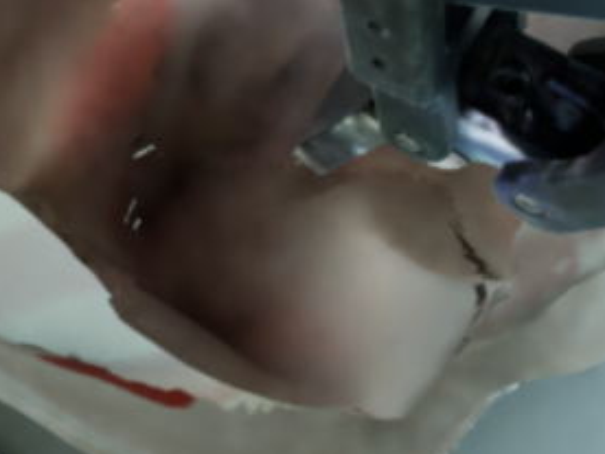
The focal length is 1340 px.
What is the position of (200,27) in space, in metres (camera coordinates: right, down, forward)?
(-0.021, -0.042, 0.279)

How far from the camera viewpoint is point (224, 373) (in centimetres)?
27.1

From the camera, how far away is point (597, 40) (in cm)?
20.0

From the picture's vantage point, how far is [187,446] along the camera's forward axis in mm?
316

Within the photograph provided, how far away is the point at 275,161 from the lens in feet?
1.007

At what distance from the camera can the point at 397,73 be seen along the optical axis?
17.3 cm

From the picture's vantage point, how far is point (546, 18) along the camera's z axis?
13.12 inches

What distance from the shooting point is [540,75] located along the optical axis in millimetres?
198

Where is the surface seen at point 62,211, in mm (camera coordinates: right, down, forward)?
(-51, -3, 279)

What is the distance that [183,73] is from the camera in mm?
283

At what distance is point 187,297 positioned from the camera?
0.291m
